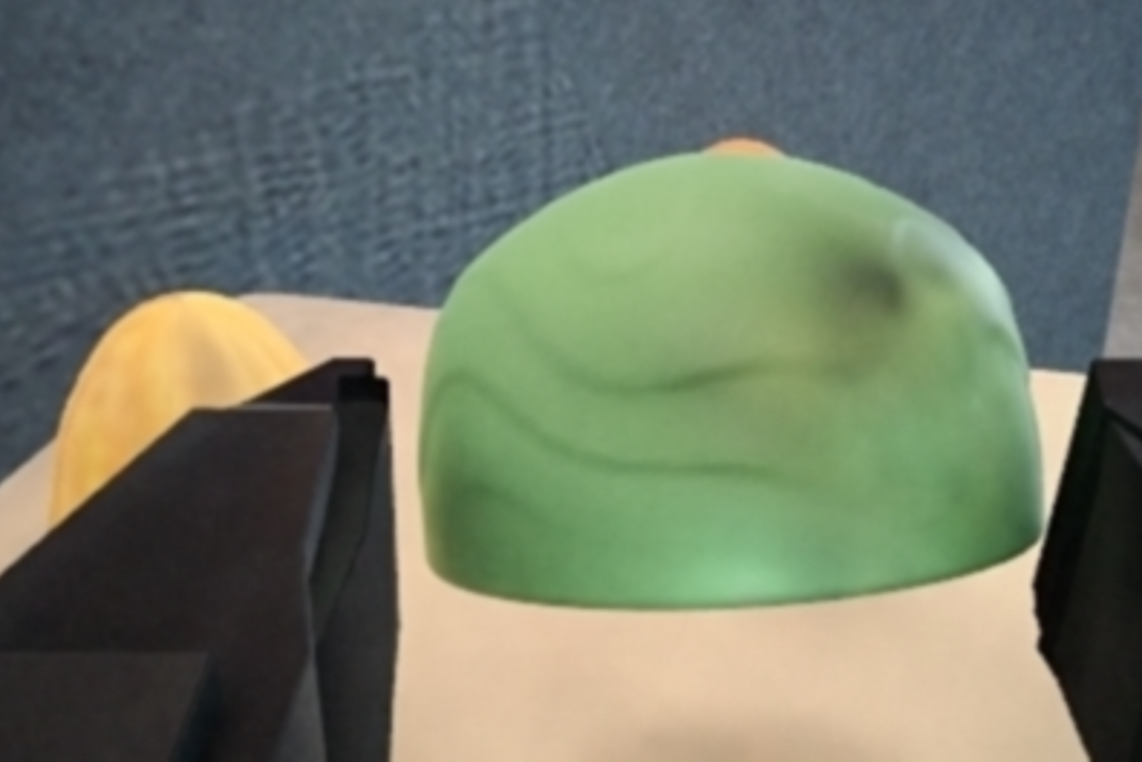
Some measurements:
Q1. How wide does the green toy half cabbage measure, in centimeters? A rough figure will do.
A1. From the image, the width of the green toy half cabbage is estimated at 5 cm.

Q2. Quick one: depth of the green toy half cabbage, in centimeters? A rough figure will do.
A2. From the lens, the green toy half cabbage is about 9 cm away.

